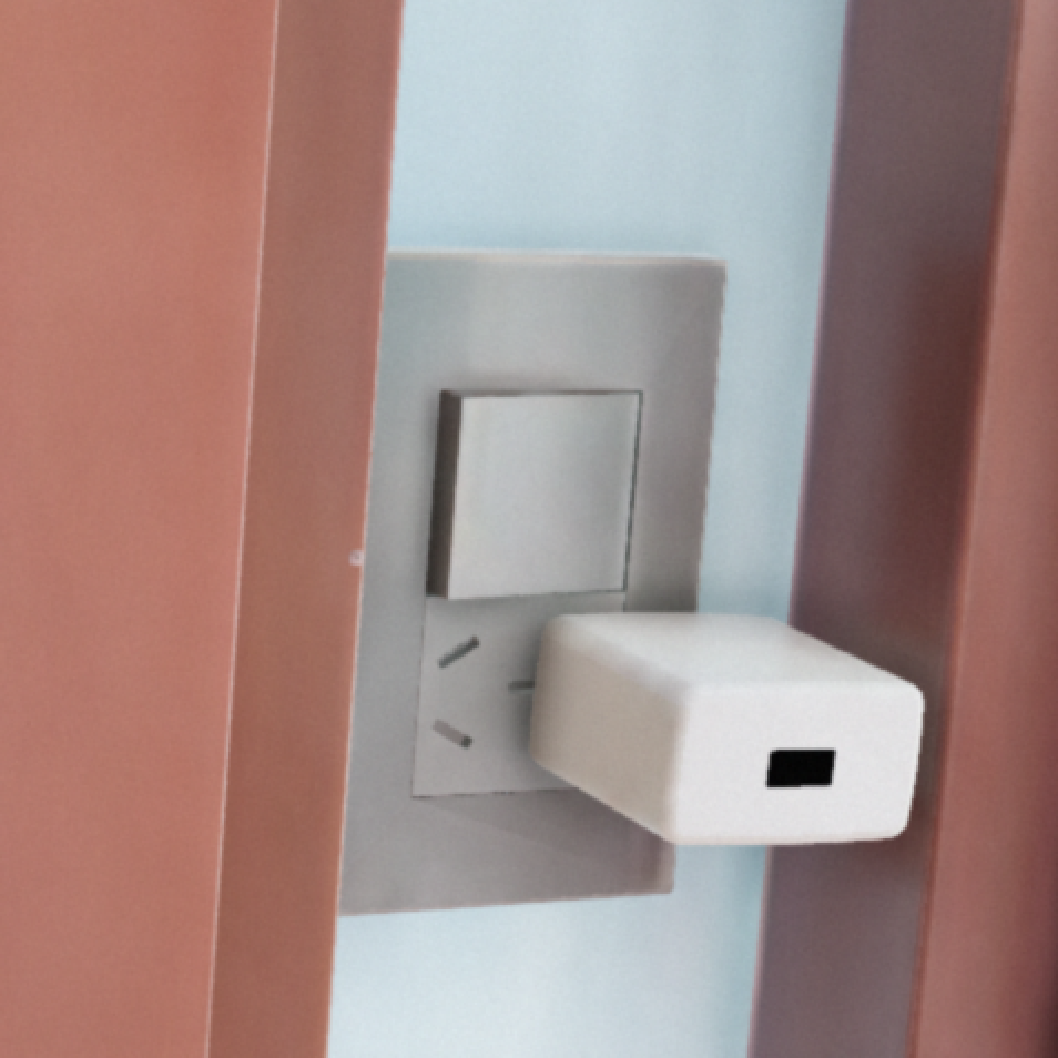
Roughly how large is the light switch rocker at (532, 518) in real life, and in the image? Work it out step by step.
Real span ≈ 3.7 cm
Opposite edges: (532, 390), (532, 594)
Span in pixels = 594 - 390 = 204 px
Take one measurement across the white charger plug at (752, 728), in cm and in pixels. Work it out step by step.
Real span ≈ 7.0 cm
Opposite edges: (530, 728), (920, 728)
Span in pixels = 920 - 530 = 390 px
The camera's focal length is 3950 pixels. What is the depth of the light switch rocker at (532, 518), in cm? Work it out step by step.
Depth = focal length * real span / span in pixels = 3950 * 3.7 / 204 = 71.6 cm
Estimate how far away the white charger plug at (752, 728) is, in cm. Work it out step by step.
Depth = focal length * real span / span in pixels = 3950 * 7.0 / 390 = 70.9 cm
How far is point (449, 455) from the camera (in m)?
0.681
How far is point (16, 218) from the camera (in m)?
0.572
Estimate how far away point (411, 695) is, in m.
0.690
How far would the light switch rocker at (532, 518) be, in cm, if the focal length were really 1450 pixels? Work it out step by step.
Depth = focal length * real span / span in pixels = 1450 * 3.7 / 204 = 26.3 cm
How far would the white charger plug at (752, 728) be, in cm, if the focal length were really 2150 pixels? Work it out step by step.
Depth = focal length * real span / span in pixels = 2150 * 7.0 / 390 = 38.6 cm
